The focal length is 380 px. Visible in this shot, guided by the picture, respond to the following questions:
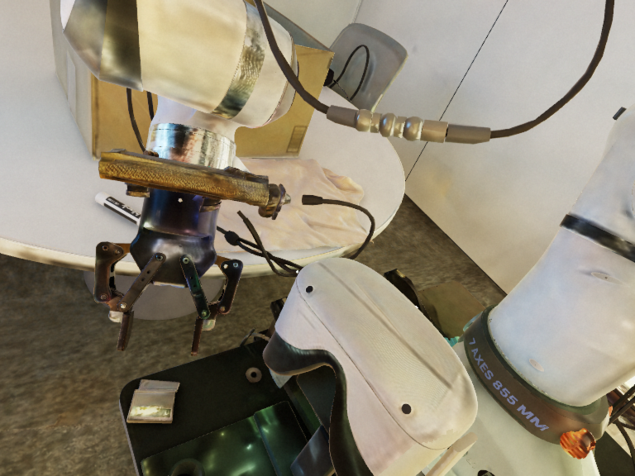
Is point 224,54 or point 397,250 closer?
point 224,54

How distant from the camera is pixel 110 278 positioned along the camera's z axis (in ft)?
1.252

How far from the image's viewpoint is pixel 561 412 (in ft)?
1.024

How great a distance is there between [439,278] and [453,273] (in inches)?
5.21

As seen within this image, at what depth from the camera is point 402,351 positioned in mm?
257

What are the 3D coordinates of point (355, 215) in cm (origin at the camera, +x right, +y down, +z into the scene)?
(8.3, -4.9, 81.4)

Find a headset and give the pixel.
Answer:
[416,411]

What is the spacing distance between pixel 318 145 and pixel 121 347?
82.1 cm

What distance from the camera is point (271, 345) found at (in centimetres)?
33.3

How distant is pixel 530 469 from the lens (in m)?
0.327

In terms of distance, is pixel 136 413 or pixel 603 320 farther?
pixel 136 413

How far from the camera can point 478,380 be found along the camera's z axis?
35.6cm

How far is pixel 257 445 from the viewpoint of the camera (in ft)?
1.256

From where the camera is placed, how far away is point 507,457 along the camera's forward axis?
33.5cm

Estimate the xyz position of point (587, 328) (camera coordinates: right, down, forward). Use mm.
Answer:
(203, 68, 282)

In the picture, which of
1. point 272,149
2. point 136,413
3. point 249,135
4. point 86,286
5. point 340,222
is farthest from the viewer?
point 86,286

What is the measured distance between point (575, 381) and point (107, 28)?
0.427 m

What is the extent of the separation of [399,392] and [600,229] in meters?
0.213
